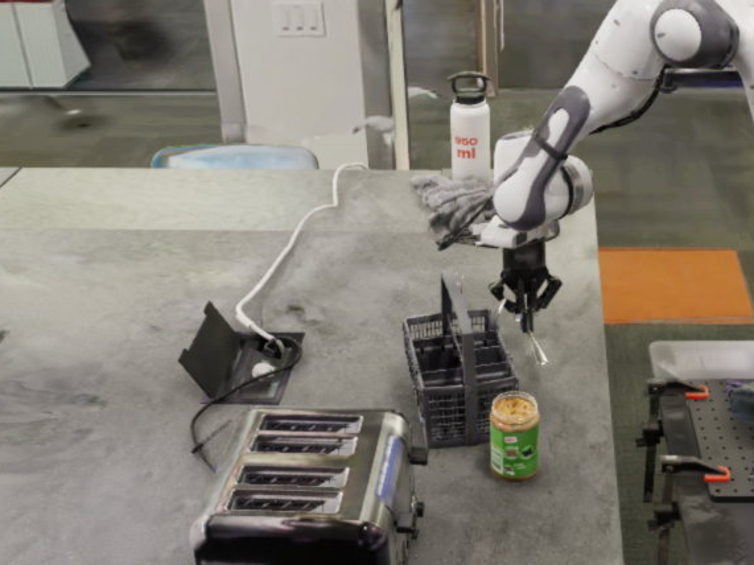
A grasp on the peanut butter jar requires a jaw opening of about 0.07m.
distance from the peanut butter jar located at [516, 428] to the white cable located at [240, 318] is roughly 0.68m
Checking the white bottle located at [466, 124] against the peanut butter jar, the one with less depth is the peanut butter jar.
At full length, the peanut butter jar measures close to 0.14m.
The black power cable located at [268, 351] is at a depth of 1.98m.
